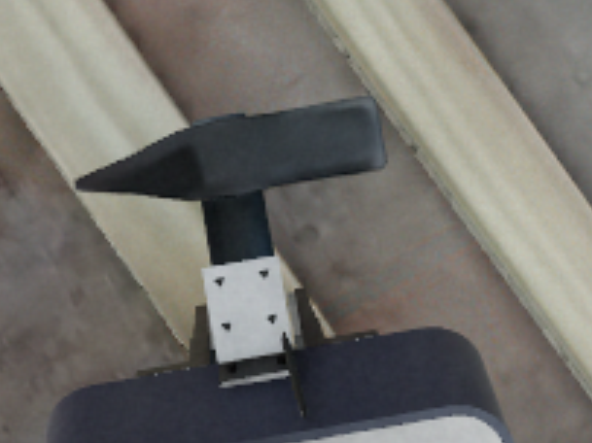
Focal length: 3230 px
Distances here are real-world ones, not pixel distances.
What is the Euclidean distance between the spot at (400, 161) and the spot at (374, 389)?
0.3 metres
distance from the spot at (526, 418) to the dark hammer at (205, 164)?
0.2 metres
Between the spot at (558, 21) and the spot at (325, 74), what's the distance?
0.1 metres
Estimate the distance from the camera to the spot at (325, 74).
1.4 metres
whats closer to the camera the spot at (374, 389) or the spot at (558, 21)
the spot at (374, 389)
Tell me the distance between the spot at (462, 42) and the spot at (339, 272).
0.1 metres
